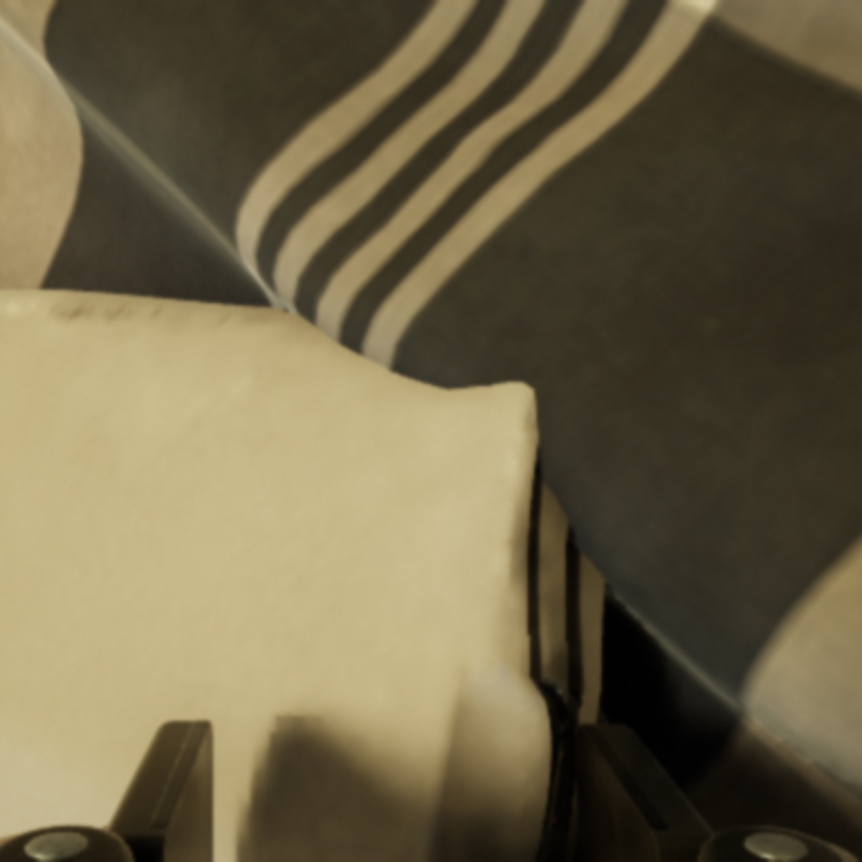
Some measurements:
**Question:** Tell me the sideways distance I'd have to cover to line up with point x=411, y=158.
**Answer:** 0.004 meters right to line up with point x=411, y=158.

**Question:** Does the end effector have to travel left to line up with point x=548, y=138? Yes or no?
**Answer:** No.

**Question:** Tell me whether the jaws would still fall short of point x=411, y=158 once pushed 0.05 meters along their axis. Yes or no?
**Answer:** No.

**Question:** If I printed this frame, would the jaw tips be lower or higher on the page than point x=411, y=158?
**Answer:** The jaw tips are lower in the frame.

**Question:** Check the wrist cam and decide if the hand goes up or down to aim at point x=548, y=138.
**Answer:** Should be up.

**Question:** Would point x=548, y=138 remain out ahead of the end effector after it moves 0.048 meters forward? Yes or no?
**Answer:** No.

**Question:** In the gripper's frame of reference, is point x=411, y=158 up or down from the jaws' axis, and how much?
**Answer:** The gripper should go 0.083 meters up.

